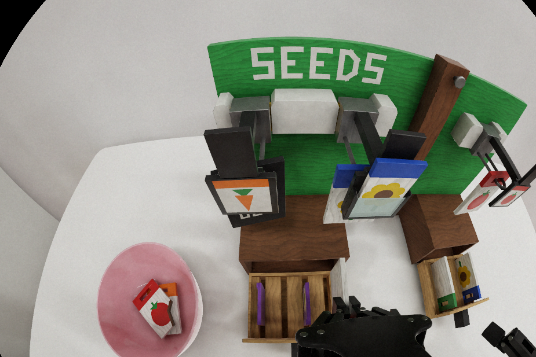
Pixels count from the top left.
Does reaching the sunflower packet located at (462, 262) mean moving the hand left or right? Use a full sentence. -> To center on the sunflower packet located at (462, 262), the arm must translate right.
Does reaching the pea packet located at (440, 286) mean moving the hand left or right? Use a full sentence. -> To center on the pea packet located at (440, 286), the arm must translate right.
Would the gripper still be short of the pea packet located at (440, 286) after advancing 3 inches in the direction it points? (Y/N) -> N.
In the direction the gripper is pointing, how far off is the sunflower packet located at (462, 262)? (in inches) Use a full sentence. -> The forward distance from the fingertips along the gripper's pointing direction to the sunflower packet located at (462, 262) is 2.6 inches.
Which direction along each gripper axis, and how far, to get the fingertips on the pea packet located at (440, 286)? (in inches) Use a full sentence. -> Measured from the fingertips in the gripper's frame, the pea packet located at (440, 286) lies 6.2 inches right, 0.7 inches down and 2.1 inches forward.
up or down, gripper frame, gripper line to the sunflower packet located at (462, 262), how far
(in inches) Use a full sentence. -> The vertical component of the sunflower packet located at (462, 262)'s offset from the gripper axis, in the wrist image, is 0.3 inches up.
